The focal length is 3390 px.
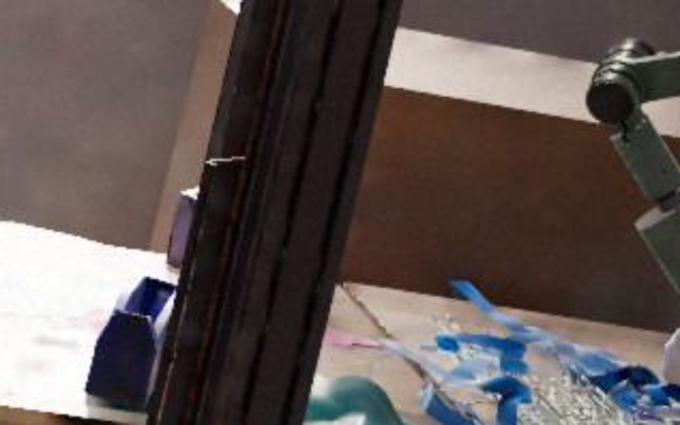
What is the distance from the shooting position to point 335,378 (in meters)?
3.755

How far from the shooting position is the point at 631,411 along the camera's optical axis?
4.008m

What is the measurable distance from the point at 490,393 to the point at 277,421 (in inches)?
33.81

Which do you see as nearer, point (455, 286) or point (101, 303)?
point (101, 303)

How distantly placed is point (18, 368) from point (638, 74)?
73.6 cm

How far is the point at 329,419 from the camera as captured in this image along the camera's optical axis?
145.26 inches

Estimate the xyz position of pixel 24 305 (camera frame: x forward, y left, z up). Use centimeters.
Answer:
(385.9, 36.0, -10.6)

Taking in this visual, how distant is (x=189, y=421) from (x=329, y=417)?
54.2cm

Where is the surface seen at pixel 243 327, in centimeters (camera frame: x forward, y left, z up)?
(307.0, 8.8, -10.4)

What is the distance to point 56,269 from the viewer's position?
13.330 feet

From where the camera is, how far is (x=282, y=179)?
9.983 feet

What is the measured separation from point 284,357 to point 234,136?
0.680 ft

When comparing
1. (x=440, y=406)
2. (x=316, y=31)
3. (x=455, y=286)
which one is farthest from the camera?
(x=455, y=286)

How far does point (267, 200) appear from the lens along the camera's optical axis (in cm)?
305.6

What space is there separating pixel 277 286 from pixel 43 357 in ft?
2.073

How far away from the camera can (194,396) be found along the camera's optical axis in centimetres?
315.0

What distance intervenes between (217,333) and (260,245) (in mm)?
121

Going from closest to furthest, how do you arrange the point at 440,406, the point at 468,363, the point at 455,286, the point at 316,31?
the point at 316,31
the point at 440,406
the point at 468,363
the point at 455,286

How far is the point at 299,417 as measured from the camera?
3111mm

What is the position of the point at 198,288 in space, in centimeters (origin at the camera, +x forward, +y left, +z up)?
(313.3, 13.1, -7.0)

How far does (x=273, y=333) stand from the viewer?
3.081 metres

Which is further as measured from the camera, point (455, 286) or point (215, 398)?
point (455, 286)
